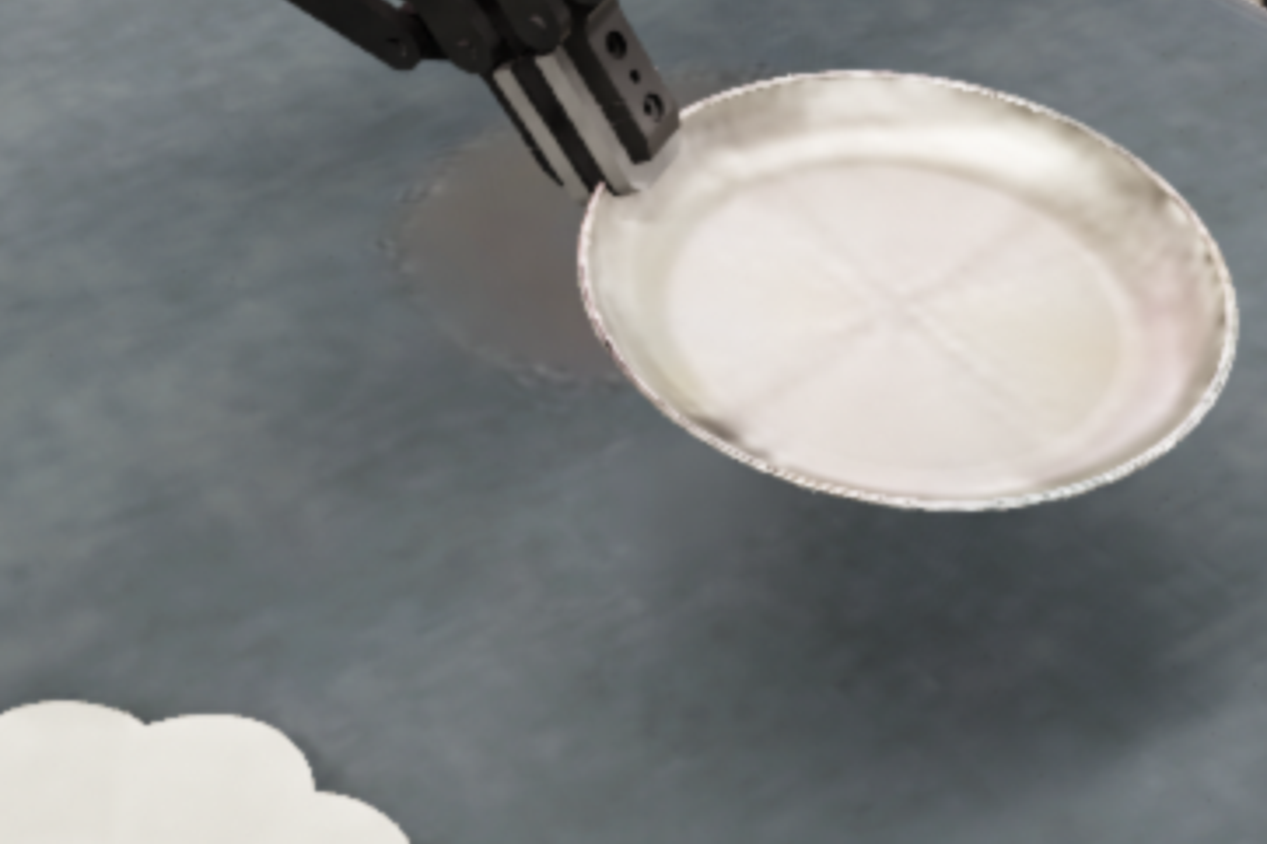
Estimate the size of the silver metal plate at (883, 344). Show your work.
Real span ≈ 13.5 cm
Edges: (581, 225), (1235, 356)
Span in pixels = √((1235 - 581)² + (356 - 225)²) = 667 px
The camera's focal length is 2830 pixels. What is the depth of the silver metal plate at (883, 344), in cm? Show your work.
Depth = focal length · real span / span in pixels = 2830 · 13.5 / 667 = 57.3 cm
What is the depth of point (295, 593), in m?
0.68
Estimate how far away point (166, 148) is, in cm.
87.3
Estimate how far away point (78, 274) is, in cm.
82.1
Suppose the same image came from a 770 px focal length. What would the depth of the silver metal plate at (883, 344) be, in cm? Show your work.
Depth = focal length · real span / span in pixels = 770 · 13.5 / 667 = 15.6 cm
